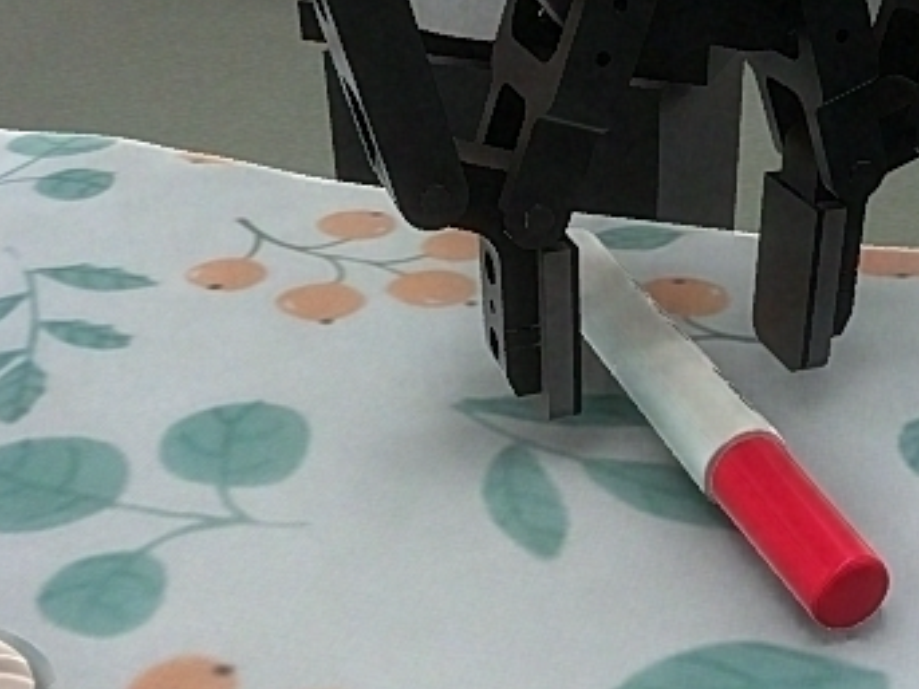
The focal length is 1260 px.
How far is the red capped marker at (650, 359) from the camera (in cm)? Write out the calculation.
True span ≈ 1.7 cm
Edge pixels: (621, 385), (683, 332)
Apparent span = √((683 − 621)² + (385 − 332)²) = 82 px
Distance = focal length × true span ÷ apparent span = 1260 × 1.7 ÷ 82 = 26.1 cm
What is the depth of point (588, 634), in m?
0.206
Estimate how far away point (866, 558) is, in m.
0.199
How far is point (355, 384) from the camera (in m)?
0.273
